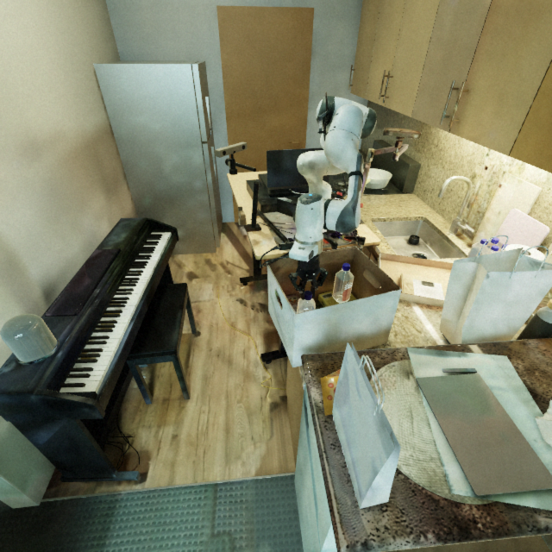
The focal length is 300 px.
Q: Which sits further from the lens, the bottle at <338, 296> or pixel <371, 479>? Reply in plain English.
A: the bottle at <338, 296>
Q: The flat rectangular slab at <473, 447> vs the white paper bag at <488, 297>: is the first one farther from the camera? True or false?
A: False.
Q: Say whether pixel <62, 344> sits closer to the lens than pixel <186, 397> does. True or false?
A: True.
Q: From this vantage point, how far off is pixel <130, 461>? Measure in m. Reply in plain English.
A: It's 1.61 meters away.
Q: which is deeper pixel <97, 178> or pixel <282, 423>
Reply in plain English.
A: Pixel <97, 178>, it's more distant.
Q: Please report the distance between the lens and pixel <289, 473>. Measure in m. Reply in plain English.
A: I'd estimate 1.56 meters.
